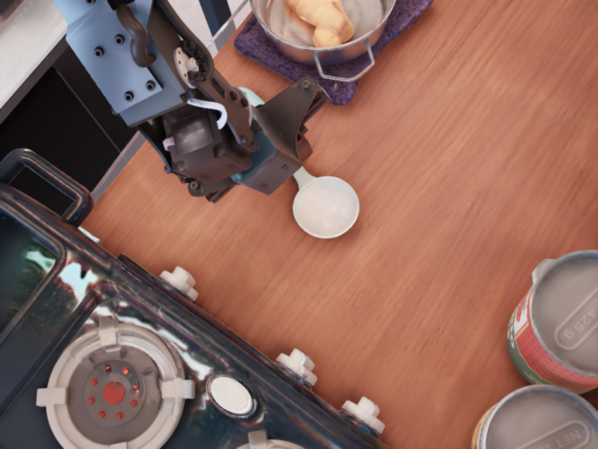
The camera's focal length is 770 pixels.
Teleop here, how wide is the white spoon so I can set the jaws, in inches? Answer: Approximately 1.7 inches
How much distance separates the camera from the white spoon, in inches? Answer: Approximately 19.9 inches
